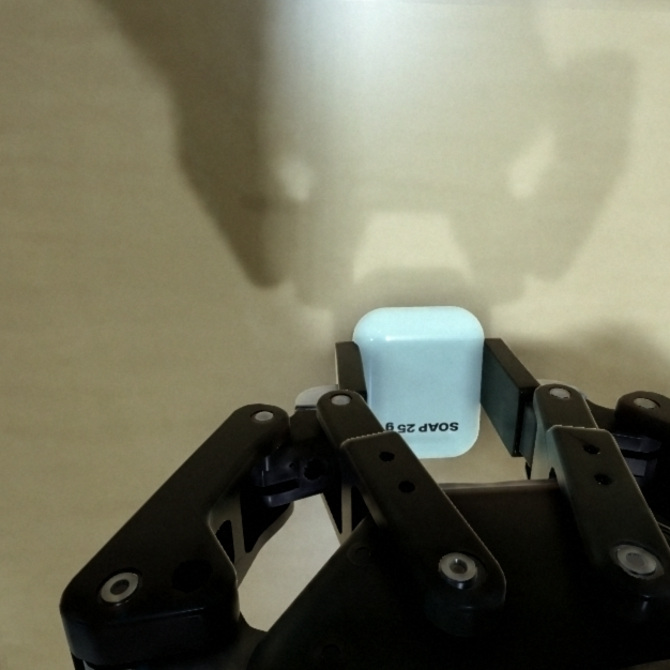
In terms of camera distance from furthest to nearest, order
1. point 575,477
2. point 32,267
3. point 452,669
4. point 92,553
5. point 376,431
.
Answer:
point 92,553
point 32,267
point 376,431
point 575,477
point 452,669

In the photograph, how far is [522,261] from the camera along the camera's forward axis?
170mm

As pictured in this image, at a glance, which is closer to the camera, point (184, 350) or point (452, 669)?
point (452, 669)

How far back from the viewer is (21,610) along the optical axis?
8.14 inches

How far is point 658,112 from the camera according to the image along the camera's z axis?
0.156 metres

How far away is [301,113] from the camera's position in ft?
0.506

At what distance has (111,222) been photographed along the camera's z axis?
16.3 centimetres

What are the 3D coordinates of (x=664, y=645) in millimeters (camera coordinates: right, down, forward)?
(43, 41, 66)

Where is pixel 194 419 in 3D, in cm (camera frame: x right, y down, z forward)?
(-5.0, 3.0, 18.4)

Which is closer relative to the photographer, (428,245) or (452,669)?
(452,669)

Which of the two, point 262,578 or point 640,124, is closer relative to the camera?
point 640,124

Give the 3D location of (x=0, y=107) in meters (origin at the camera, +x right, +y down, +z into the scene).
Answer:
(-0.100, -0.068, 0.152)

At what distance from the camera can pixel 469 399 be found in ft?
0.531

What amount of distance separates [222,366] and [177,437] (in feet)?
0.105

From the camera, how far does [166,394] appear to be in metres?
0.181

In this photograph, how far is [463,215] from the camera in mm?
165

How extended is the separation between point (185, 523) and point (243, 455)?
0.78 inches

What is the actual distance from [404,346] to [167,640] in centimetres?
10.1

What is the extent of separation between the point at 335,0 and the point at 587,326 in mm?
137

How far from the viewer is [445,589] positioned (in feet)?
0.222

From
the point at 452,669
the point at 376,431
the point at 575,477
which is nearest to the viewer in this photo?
the point at 452,669

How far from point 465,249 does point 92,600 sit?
0.139 metres

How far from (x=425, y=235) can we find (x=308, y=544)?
127 millimetres
